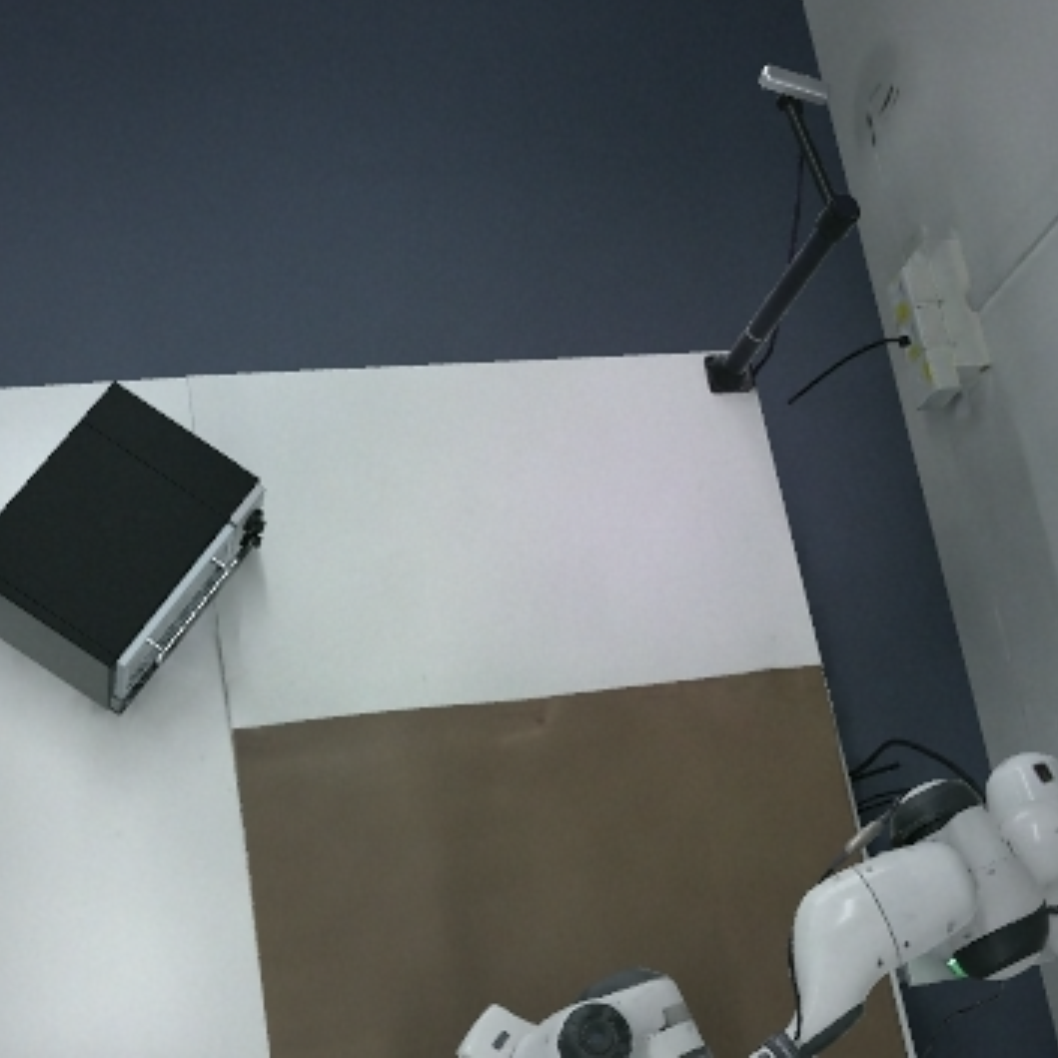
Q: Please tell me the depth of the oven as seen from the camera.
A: Somewhere near 2.28 m.
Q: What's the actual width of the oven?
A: It's about 0.33 m across.
